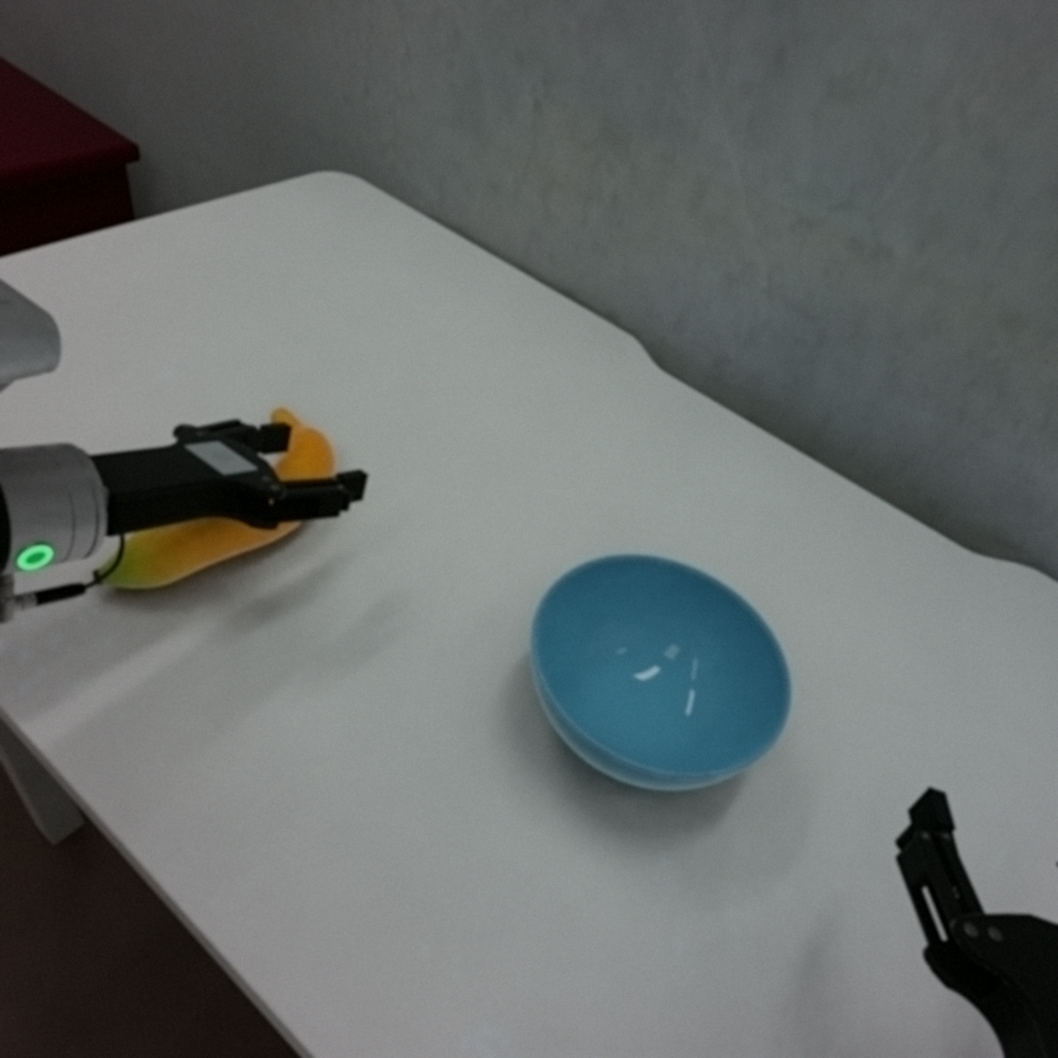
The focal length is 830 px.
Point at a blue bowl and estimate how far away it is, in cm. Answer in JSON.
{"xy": [639, 669], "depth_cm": 51.8}
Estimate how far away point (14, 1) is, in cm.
122.3
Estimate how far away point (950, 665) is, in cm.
57.9
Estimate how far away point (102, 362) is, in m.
0.639
